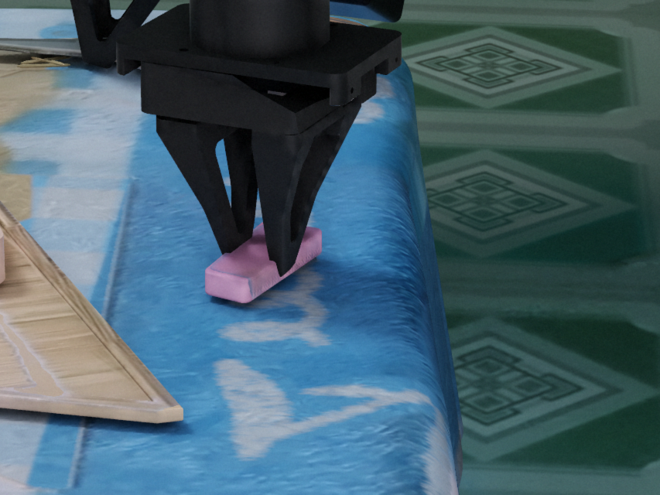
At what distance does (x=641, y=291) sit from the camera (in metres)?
2.61

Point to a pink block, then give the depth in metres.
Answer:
[245,261], 1.137 metres

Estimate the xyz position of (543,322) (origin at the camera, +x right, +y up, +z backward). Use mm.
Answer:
(197, -70, -2537)

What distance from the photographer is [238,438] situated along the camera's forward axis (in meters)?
1.00

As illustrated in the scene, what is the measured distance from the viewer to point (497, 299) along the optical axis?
258.6cm

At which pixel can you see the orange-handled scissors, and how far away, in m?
(59, 49), 1.417 m

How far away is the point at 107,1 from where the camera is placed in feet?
4.70

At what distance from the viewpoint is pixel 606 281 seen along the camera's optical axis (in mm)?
2633

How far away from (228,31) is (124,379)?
0.498 feet

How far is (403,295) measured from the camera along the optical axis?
1147 millimetres

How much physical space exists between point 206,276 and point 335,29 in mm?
114

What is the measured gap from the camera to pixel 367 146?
1.31 meters

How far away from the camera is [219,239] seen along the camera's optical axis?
114.2 cm

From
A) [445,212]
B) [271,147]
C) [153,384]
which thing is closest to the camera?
[153,384]

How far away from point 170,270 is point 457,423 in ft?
1.00

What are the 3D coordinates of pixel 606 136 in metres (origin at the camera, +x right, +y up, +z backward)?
(0.303, 0.122, -3.018)

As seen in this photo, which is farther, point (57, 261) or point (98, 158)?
point (98, 158)

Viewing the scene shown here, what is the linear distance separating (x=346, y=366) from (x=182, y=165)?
11.6 centimetres

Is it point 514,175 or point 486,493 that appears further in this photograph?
point 514,175
